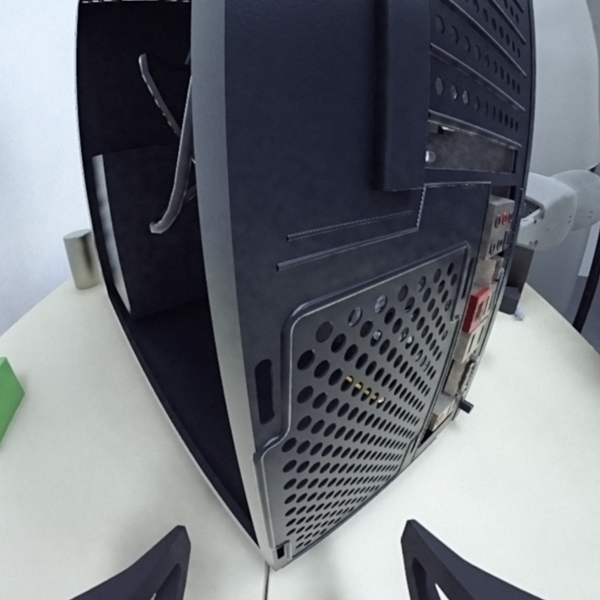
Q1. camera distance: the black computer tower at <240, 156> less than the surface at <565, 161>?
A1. yep

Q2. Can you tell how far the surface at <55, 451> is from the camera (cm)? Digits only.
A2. 19.3

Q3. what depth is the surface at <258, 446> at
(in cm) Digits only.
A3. 7.8

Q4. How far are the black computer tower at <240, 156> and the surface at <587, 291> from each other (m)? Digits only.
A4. 1.580

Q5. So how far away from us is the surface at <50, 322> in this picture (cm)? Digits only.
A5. 36.1

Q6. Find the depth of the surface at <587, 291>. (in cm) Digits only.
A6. 103.2

